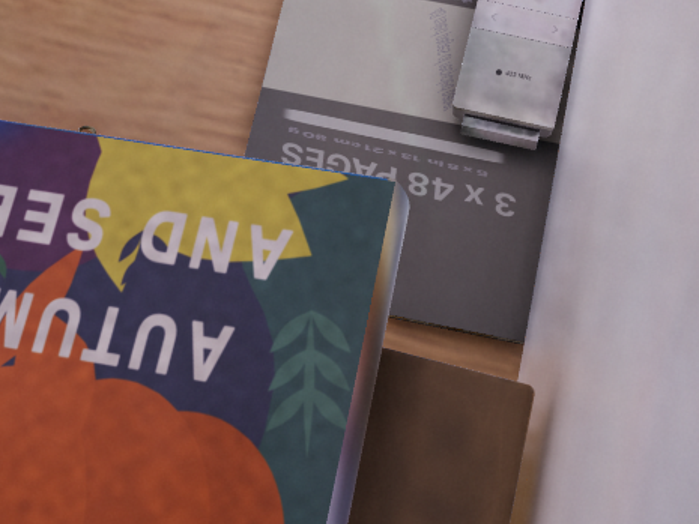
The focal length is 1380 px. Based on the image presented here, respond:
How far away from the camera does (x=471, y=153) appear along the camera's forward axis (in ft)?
1.908

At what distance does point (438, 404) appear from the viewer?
375 millimetres

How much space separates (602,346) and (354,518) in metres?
0.112

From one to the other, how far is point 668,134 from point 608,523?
0.070m

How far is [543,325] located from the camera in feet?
1.541

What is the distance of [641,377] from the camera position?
0.220m

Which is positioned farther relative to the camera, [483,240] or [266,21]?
[266,21]

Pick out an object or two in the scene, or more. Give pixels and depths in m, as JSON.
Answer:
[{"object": "small white remote control", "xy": [505, 99], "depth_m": 0.572}]

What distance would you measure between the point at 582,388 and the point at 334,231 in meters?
0.081

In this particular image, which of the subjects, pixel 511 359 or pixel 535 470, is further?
pixel 511 359

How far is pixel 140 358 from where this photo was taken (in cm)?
34.1

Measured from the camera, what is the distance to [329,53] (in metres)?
0.597

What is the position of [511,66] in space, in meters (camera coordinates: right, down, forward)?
(0.068, -0.082, 0.577)

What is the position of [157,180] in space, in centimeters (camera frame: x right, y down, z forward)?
(-5.0, -2.1, 36.0)

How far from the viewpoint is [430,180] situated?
0.578m

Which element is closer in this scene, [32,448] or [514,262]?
[32,448]

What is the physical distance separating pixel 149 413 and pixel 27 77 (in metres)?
0.306

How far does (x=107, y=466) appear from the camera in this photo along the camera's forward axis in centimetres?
33.1
